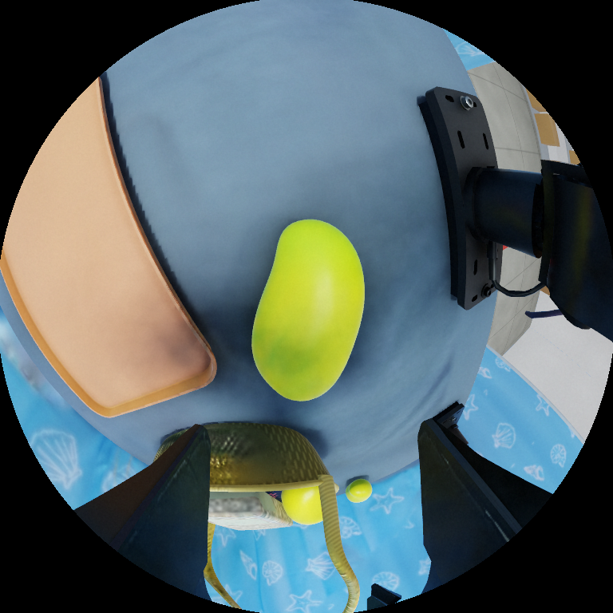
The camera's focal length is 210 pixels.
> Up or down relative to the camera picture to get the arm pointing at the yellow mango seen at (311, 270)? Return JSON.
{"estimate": "up"}
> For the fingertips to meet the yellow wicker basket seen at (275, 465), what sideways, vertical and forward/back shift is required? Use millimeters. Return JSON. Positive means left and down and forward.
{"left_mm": 34, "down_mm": 103, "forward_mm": 78}
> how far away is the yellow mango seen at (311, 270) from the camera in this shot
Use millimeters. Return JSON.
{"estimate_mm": 95}
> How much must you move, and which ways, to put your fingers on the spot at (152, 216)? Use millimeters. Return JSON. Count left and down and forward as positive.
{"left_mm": 102, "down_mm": -110, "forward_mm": 48}
